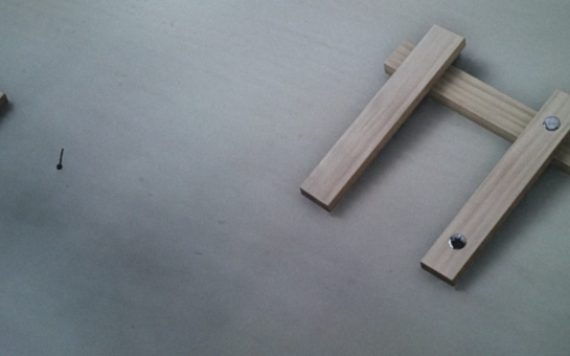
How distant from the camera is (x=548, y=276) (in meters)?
0.691

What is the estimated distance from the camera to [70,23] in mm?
809

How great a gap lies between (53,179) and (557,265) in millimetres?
242

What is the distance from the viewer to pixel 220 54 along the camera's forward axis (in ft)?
2.577

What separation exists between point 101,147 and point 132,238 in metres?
0.057

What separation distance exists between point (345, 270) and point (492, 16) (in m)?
0.164

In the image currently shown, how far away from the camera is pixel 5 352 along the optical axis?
69.8 centimetres

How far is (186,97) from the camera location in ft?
2.532

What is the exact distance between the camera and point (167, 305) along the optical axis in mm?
704

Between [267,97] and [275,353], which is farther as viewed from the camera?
[267,97]

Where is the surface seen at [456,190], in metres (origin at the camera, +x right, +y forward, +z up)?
(0.079, 0.723, -0.006)

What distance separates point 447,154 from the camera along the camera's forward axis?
735 mm

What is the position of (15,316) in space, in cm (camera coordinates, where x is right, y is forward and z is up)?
(-12.2, 70.9, -6.3)

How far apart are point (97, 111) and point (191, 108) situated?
1.86 inches

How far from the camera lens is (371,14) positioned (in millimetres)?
791
